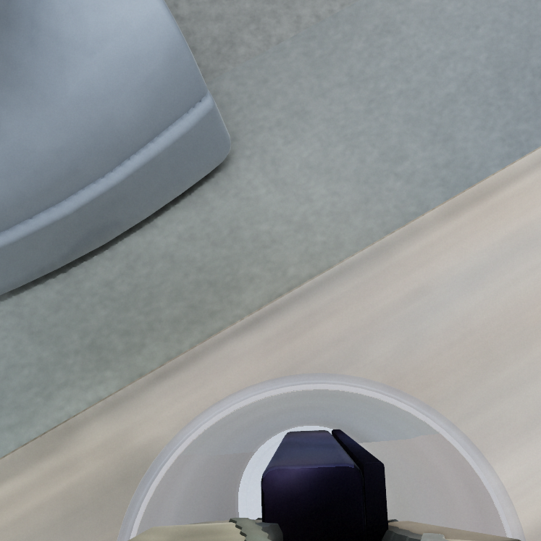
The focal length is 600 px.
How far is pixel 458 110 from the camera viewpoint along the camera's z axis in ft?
2.53

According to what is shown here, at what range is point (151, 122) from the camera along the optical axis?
579 millimetres

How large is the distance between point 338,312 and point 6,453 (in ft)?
1.91

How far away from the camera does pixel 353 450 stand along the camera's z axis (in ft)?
0.46

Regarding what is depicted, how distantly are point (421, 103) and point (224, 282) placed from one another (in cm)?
34.4

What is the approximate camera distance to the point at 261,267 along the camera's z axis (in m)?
0.74

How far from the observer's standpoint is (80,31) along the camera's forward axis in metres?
0.50

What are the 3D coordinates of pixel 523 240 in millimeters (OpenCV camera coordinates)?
(117, -14, 272)

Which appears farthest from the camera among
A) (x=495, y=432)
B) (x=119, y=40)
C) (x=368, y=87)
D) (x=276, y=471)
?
(x=368, y=87)

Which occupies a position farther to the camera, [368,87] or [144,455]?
[368,87]

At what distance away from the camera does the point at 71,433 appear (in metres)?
0.26

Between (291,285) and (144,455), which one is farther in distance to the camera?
(291,285)

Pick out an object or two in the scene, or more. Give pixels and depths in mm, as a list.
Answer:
- black eraser [325, 531]: 110 mm

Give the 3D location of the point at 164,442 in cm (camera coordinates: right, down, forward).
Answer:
(-4.6, 7.5, 26.1)

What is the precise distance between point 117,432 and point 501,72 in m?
0.71

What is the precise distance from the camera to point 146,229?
755 millimetres

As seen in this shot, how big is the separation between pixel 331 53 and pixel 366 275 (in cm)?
59.9

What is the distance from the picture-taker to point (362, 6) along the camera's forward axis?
0.81 meters
